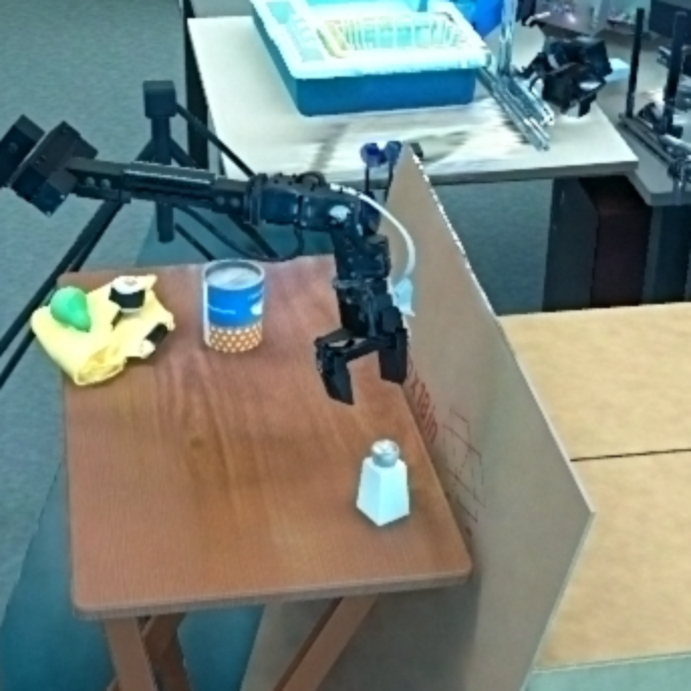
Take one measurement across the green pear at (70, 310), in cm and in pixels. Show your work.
Physical size ≈ 4.0 cm
Edge pixels: (50, 310), (88, 310)
Size in the image = 88 - 50 = 38 px
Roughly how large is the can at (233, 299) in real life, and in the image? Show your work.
Physical size ≈ 9.9 cm
Edge pixels: (233, 260), (233, 352)
Size in the image = 352 - 260 = 92 px
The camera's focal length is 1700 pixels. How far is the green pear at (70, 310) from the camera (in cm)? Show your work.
Distance from the camera = focal length × physical size / size in the image = 1700 × 4.0 / 38 = 178.9 cm
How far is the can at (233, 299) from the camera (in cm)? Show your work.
Distance from the camera = focal length × physical size / size in the image = 1700 × 9.9 / 92 = 182.9 cm
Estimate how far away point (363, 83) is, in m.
2.262
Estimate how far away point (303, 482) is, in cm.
160.0
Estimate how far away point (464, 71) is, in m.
2.284
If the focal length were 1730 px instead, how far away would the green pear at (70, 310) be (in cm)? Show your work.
Distance from the camera = focal length × physical size / size in the image = 1730 × 4.0 / 38 = 182.1 cm
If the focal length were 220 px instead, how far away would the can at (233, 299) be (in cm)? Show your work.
Distance from the camera = focal length × physical size / size in the image = 220 × 9.9 / 92 = 23.7 cm
